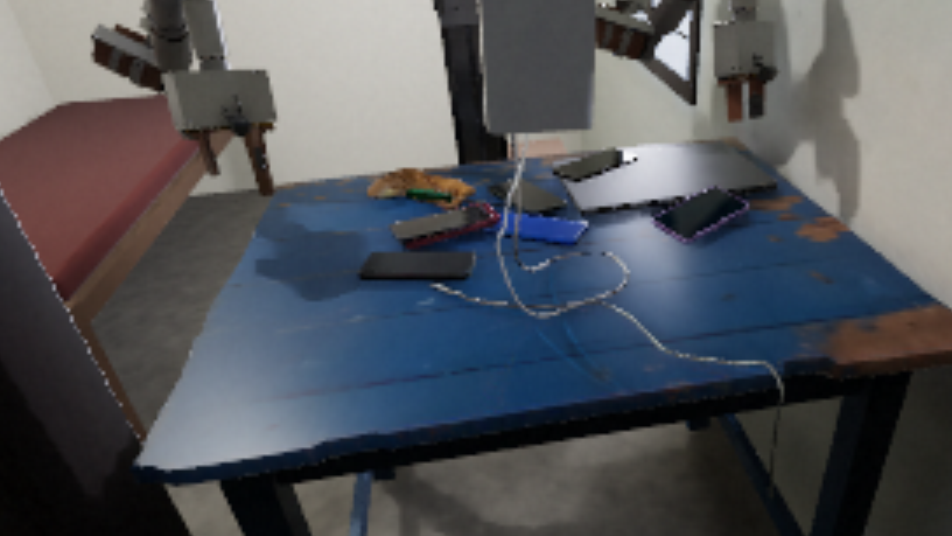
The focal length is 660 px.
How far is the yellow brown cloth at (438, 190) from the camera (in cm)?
126.4
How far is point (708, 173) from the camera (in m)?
1.23
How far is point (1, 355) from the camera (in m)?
0.57
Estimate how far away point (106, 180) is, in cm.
204.5
